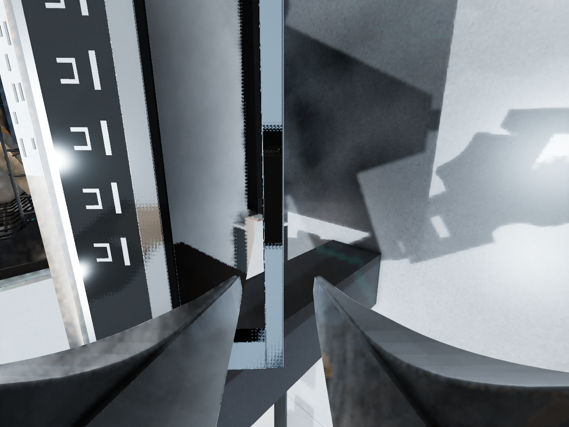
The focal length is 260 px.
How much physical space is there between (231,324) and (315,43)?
73.4 cm

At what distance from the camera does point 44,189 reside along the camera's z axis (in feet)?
0.428

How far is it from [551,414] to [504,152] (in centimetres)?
57.2

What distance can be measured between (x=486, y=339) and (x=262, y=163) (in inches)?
24.62

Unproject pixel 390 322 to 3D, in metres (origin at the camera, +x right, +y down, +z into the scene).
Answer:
(0.025, 0.025, 0.060)

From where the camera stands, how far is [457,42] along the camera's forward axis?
0.462 meters

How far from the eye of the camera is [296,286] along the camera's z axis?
0.488 metres

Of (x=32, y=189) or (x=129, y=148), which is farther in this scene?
(x=32, y=189)

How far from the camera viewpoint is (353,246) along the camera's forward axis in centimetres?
67.8

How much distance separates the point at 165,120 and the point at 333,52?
0.648m

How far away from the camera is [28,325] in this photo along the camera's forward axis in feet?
1.329

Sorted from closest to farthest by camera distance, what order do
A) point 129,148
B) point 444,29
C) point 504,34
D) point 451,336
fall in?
point 129,148, point 504,34, point 444,29, point 451,336

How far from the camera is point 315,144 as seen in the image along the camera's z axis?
710 millimetres

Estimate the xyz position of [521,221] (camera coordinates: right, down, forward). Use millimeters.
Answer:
(409, 14, 447)

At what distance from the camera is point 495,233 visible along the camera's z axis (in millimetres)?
474

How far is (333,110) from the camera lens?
655 millimetres

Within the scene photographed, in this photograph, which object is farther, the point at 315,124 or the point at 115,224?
the point at 315,124

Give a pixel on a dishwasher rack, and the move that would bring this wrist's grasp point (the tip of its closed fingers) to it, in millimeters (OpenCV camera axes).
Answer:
[2, 215], offset (-747, -28, 571)
